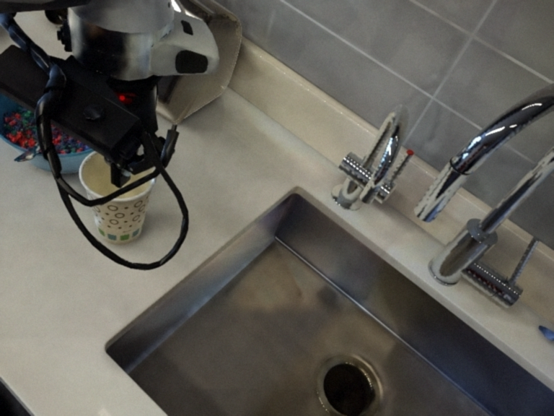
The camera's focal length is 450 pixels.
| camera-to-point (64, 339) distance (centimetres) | 51.6 |
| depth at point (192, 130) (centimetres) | 78.8 |
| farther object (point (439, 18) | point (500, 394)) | point (500, 394) |
